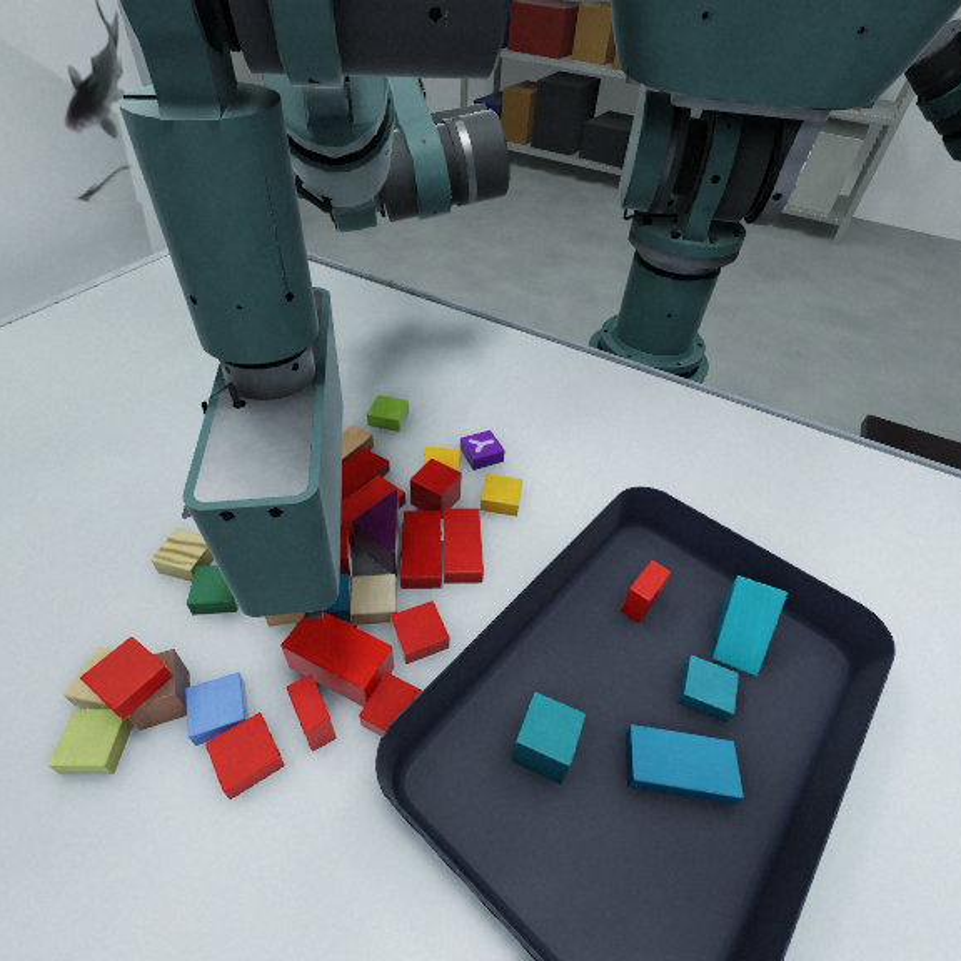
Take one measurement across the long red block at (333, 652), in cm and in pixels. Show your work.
Real size ≈ 6.0 cm
Edge pixels: (292, 630), (381, 678)
Size in the image = √((381 − 292)² + (678 − 630)²) = 101 px
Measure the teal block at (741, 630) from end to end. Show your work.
Real size ≈ 5.6 cm
Edge pixels: (729, 665), (760, 582)
Size in the image = √((760 − 729)² + (665 − 582)²) = 89 px
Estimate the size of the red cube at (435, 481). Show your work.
Real size ≈ 3.9 cm
Edge pixels: (433, 510), (437, 460)
Size in the image = √((437 − 433)² + (510 − 460)²) = 50 px
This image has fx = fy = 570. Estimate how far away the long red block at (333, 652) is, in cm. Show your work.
Depth = focal length × real size / size in the image = 570 × 6.0 / 101 = 33.9 cm
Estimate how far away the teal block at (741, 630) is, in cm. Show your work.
Depth = focal length × real size / size in the image = 570 × 5.6 / 89 = 35.9 cm
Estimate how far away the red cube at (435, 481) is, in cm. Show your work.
Depth = focal length × real size / size in the image = 570 × 3.9 / 50 = 44.5 cm
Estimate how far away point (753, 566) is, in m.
0.396
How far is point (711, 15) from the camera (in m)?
0.431
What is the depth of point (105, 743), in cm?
30.0
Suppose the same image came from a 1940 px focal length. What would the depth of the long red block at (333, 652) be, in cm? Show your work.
Depth = focal length × real size / size in the image = 1940 × 6.0 / 101 = 115.2 cm
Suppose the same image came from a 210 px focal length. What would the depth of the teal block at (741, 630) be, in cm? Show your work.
Depth = focal length × real size / size in the image = 210 × 5.6 / 89 = 13.2 cm
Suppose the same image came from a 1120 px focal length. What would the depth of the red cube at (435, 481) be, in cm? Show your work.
Depth = focal length × real size / size in the image = 1120 × 3.9 / 50 = 87.4 cm
